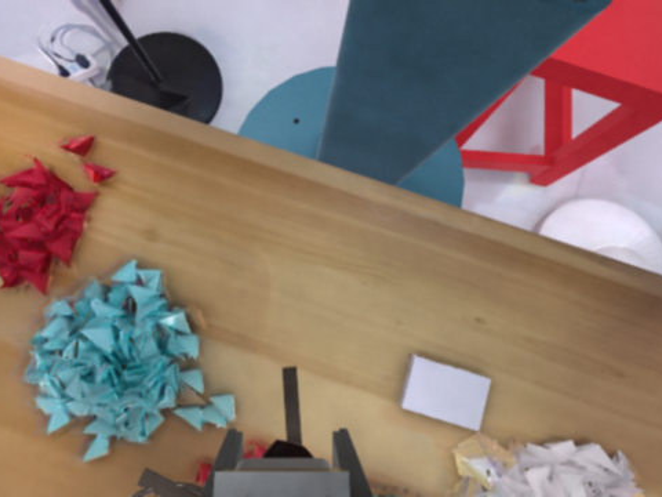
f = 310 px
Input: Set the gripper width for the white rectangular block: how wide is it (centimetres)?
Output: Around 4.2 centimetres, I'd say.
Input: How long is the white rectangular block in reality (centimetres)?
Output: Looks like 6.3 centimetres.
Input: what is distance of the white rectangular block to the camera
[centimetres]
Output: Estimated at 25.0 centimetres.
